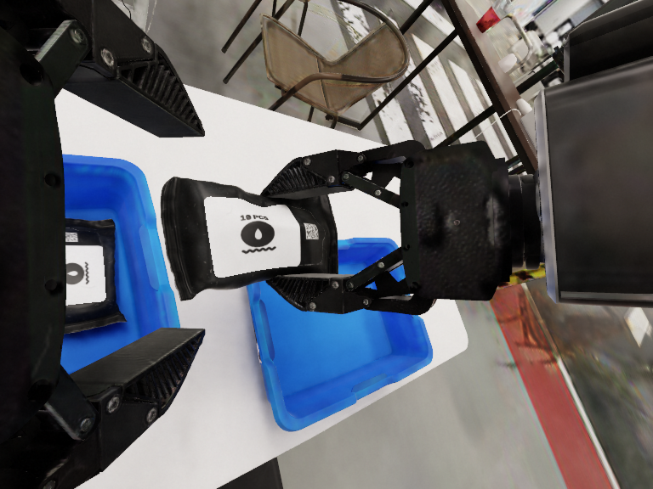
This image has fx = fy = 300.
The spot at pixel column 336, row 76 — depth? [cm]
about 112.7 cm
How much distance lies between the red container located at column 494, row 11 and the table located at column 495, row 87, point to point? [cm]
about 46.0 cm
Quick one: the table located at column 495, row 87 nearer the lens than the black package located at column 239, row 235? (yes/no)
no
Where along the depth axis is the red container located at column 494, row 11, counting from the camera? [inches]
about 53.0 in
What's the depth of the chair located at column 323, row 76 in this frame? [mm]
about 1120 mm
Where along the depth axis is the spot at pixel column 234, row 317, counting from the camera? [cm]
about 42.1 cm
